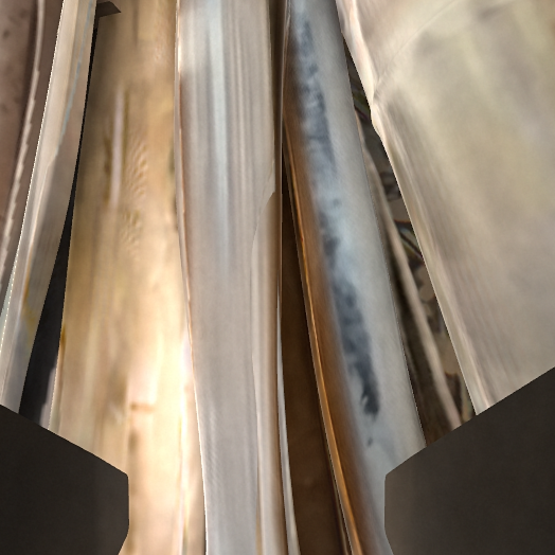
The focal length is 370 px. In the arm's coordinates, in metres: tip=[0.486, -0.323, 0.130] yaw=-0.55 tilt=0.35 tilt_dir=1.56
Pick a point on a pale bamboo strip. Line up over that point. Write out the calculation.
Pale bamboo strip: pixel (46, 244)
Going straight down, the gripper lands at: (300, 417)
Gap right in the image ≈ -0.085 m
Gap up in the image ≈ 0.064 m
Image right, in the arm's axes = (cos(yaw), sin(yaw)) = (cos(-0.55), sin(-0.55)) = (0.853, -0.523)
Image up, in the arm's axes = (-sin(yaw), cos(yaw)) = (0.523, 0.853)
Move = gap right · image right + gap up · image up = -0.085 · (0.853, -0.523) + 0.064 · (0.523, 0.853) = (-0.039, 0.099) m
Goal = tip + move = (0.486, -0.323) + (-0.039, 0.099) = (0.447, -0.224) m
Length of the move = √((-0.039)² + 0.099²) = 0.106 m
Lined up before the move (within 0.02 m)? 0.106 ≥ 0.02, so no
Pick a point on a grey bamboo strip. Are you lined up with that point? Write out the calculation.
Grey bamboo strip: pixel (226, 126)
Going straight down, the gripper lands at: (300, 417)
Gap right in the image ≈ -0.022 m
Gap up in the image ≈ 0.112 m
Image right, in the arm's axes = (cos(yaw), sin(yaw)) = (cos(-0.55), sin(-0.55)) = (0.853, -0.523)
Image up, in the arm's axes = (-sin(yaw), cos(yaw)) = (0.523, 0.853)
Move = gap right · image right + gap up · image up = -0.022 · (0.853, -0.523) + 0.112 · (0.523, 0.853) = (0.040, 0.107) m
Goal = tip + move = (0.486, -0.323) + (0.040, 0.107) = (0.526, -0.216) m
Length of the move = √(0.040² + 0.107²) = 0.114 m
Lined up (within 0.02 m)? 0.114 ≥ 0.02, so no
